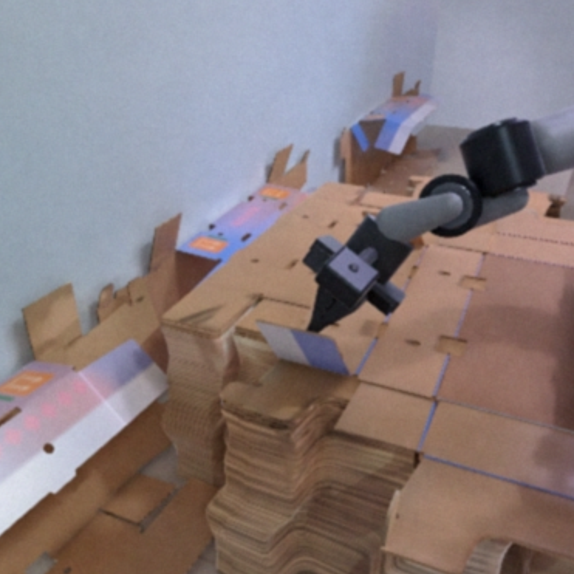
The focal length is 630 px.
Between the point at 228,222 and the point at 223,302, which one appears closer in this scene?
the point at 223,302

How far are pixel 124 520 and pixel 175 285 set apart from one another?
1.341 ft

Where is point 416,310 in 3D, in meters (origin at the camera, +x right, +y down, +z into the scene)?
(0.168, 0.030, 0.814)

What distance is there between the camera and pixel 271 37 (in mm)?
1299

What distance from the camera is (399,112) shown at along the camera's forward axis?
2.028m

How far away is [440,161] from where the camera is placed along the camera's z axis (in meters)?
2.429

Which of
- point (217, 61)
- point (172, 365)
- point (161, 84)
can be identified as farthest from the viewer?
point (217, 61)

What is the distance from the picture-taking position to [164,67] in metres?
0.978

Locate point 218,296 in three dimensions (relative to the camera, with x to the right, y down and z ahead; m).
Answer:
(-0.093, 0.013, 0.851)

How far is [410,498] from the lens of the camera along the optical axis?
1.708 ft

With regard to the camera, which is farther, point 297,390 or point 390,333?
point 390,333

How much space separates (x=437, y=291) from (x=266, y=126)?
26.08 inches

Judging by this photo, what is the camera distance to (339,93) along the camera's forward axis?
5.751ft

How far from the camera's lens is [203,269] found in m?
1.200

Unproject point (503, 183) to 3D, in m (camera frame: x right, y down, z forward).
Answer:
(0.189, -0.091, 0.552)

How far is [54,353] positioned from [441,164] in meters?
1.884

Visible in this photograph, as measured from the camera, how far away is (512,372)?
0.696 m

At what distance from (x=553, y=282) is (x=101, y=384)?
0.628m

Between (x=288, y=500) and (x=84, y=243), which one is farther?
(x=84, y=243)

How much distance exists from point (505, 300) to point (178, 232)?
56.6cm

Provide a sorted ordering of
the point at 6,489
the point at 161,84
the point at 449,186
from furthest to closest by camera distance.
1. the point at 161,84
2. the point at 6,489
3. the point at 449,186

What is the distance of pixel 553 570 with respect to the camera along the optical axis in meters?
0.708

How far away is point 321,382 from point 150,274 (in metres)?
0.457
